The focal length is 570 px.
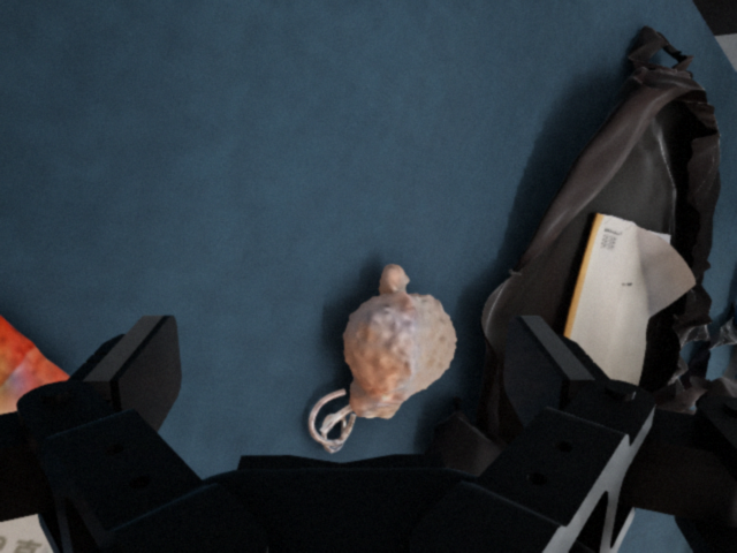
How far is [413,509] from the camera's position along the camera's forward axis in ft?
0.25

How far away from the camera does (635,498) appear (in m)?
0.10

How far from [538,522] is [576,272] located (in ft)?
1.34

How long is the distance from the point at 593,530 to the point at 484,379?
30.0 cm

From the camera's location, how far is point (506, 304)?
1.308 feet

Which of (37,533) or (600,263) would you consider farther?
(600,263)

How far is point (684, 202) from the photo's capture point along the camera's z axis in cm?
55.2

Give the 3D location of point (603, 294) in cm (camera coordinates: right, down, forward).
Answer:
(19.4, 1.5, 46.8)

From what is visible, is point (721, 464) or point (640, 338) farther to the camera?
point (640, 338)

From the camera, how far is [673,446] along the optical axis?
97mm

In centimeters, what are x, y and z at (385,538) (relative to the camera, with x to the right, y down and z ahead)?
(0.2, 3.2, 7.0)

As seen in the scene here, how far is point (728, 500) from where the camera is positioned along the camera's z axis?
9.7 centimetres

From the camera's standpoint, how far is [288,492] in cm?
7.8

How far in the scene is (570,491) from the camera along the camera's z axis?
0.230 feet

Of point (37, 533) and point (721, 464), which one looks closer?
point (721, 464)

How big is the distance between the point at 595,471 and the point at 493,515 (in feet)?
0.06

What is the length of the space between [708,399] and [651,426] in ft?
0.04
